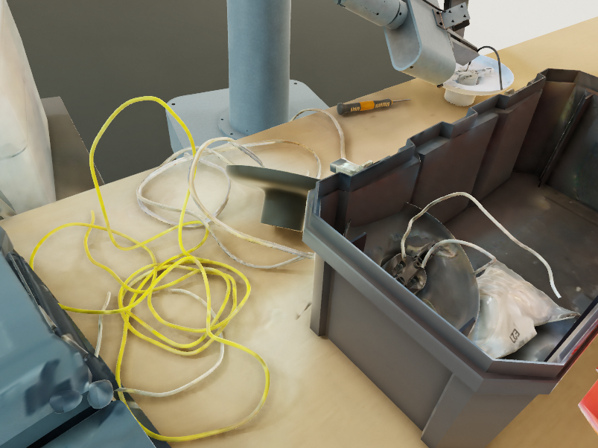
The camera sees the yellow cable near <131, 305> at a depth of 41.7 cm.
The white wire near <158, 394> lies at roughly 37.7 cm from the camera.
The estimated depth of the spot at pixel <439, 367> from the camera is 31.1 cm.
